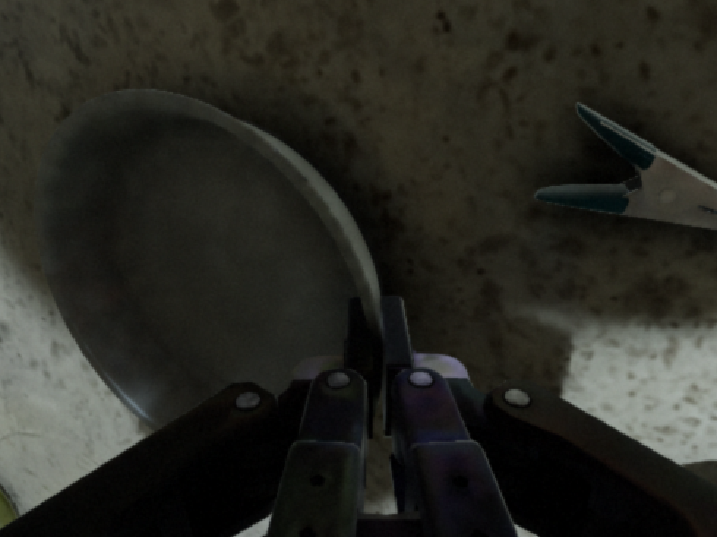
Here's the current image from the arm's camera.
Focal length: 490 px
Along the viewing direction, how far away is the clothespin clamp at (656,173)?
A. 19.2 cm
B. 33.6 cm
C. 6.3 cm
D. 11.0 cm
D. 11.0 cm

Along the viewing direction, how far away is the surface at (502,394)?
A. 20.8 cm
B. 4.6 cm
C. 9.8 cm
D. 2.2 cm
C. 9.8 cm

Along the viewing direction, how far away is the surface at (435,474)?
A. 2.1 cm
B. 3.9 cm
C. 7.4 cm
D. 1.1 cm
C. 7.4 cm

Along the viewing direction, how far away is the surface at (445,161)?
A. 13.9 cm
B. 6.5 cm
A. 13.9 cm

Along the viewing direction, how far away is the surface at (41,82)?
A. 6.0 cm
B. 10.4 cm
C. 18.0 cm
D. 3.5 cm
C. 18.0 cm

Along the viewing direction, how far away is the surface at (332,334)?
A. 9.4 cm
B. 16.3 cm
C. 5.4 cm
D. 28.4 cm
B. 16.3 cm

